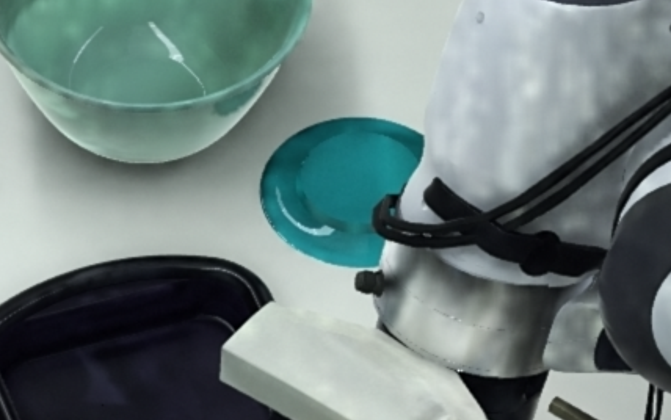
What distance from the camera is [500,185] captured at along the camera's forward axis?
215.3 cm

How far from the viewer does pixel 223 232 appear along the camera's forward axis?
8.770 ft

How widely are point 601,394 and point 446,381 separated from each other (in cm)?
43.8

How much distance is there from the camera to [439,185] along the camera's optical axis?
7.124 ft

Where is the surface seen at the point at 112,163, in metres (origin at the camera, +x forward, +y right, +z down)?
(2.701, -0.113, -0.023)

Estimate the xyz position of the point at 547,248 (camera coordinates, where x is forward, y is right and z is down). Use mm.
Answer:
(2167, 86, 16)

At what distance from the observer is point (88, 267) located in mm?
2613

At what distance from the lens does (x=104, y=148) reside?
266.7 centimetres

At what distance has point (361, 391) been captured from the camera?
2.166 metres

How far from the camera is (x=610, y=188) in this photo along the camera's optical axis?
2.167 meters

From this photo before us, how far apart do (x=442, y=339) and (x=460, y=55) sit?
0.122 m

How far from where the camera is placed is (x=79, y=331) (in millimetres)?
2613

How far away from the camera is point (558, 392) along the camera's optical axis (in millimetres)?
2612

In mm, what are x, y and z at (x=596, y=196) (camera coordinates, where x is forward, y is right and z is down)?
(2164, 105, -5)
